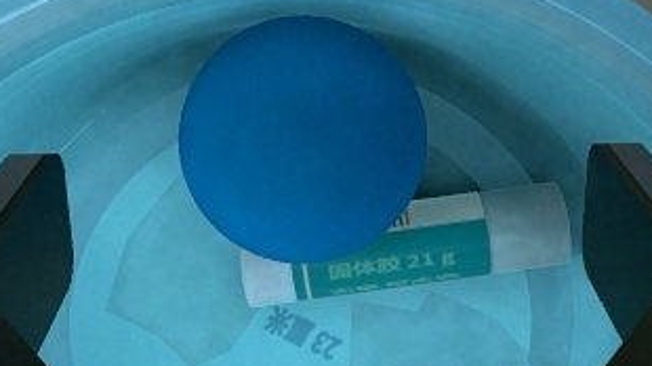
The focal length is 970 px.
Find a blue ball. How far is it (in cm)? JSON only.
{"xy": [278, 165], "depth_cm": 21.4}
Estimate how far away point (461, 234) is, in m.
0.260
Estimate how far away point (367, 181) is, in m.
0.220
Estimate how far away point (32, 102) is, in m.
0.227
